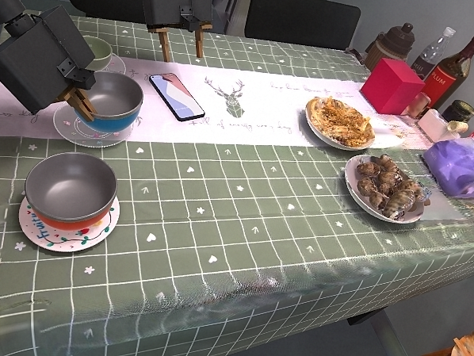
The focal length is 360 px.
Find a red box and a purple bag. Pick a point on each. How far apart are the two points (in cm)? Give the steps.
Red box: pixel (392, 76), depth ~ 98.6 cm
Purple bag: pixel (460, 173), depth ~ 83.6 cm
Difference across the image ~ 27.8 cm
Depth difference = 98.6 - 83.6 = 15.0 cm
Straight-line distance = sqrt(difference across the image**2 + depth difference**2) = sqrt(27.8**2 + 15.0**2) = 31.6 cm
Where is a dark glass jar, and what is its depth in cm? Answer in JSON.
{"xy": [457, 113], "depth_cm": 98.8}
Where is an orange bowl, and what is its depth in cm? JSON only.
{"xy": [53, 189], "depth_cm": 54.8}
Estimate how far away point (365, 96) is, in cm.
108.0
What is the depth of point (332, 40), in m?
1.277
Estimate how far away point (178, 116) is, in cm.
76.9
